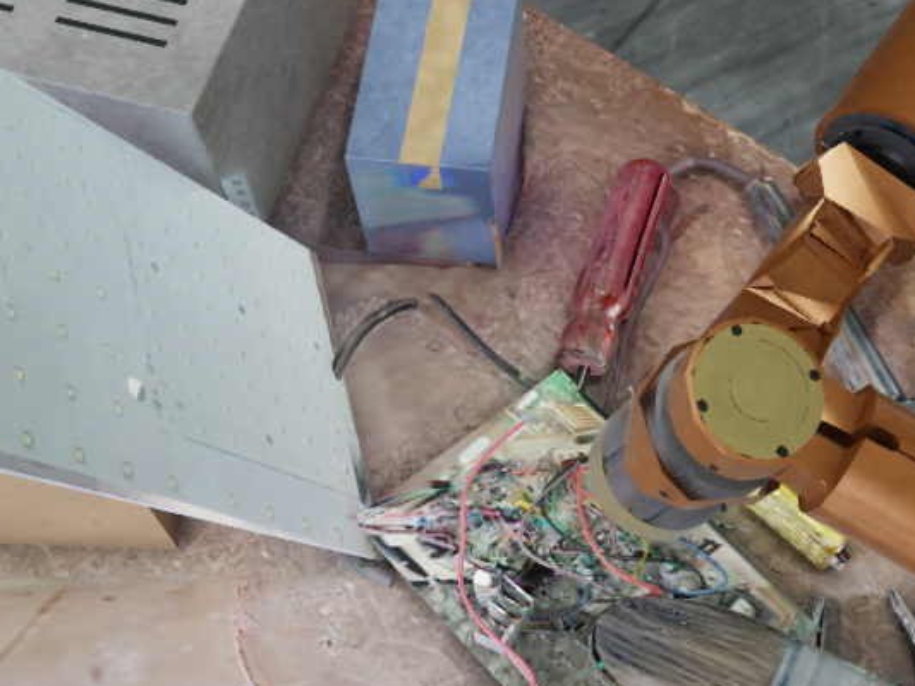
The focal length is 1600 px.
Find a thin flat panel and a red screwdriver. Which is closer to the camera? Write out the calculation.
Thin flat panel: at (210, 319), depth: about 63.8 cm
Red screwdriver: at (620, 275), depth: about 71.8 cm
Depths: 63.8 < 71.8
Closer to the camera: thin flat panel
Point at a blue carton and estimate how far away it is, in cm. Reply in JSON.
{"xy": [452, 35], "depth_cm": 70.7}
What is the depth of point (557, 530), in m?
0.643
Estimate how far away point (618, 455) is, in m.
0.517
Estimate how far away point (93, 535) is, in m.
0.665
